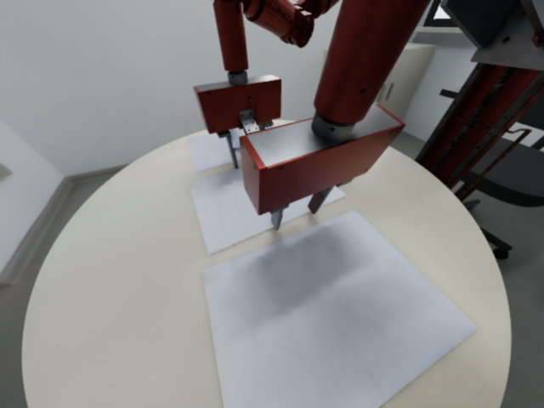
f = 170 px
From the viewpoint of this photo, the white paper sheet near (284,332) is 20.7 centimeters away.
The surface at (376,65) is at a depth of 10.1 centimeters.
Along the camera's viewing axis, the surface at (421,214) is 32.6 centimeters out.
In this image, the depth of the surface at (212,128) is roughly 34.2 centimeters.
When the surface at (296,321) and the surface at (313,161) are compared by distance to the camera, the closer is the surface at (313,161).
